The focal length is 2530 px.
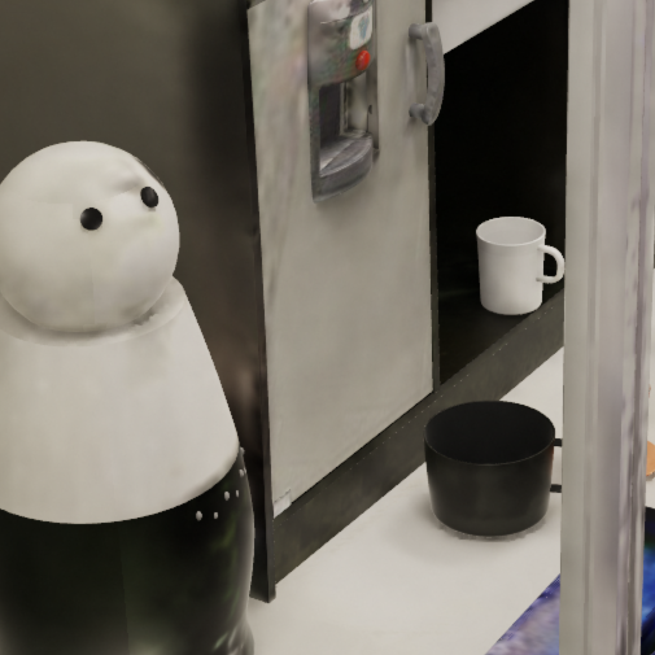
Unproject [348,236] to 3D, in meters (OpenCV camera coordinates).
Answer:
(0.019, -0.083, 2.303)

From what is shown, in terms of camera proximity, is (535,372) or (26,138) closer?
(26,138)

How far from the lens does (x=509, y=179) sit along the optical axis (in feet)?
8.980

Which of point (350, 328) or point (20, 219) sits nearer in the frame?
point (20, 219)

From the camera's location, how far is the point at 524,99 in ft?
8.810

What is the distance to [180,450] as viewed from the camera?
207.1 cm

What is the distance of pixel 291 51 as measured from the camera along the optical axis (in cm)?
215.4

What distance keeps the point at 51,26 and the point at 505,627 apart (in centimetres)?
67.1

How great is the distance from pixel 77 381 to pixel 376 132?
0.433 meters

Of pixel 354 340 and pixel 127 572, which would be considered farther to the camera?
pixel 354 340

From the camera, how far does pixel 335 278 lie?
7.549 feet

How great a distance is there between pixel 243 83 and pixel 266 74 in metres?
0.037

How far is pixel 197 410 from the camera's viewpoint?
82.05 inches

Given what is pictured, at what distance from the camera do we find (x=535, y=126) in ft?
8.837

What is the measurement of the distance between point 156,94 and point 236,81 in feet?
0.298

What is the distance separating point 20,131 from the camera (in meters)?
2.270

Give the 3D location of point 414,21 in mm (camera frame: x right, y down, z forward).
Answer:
(80, -280, 2314)
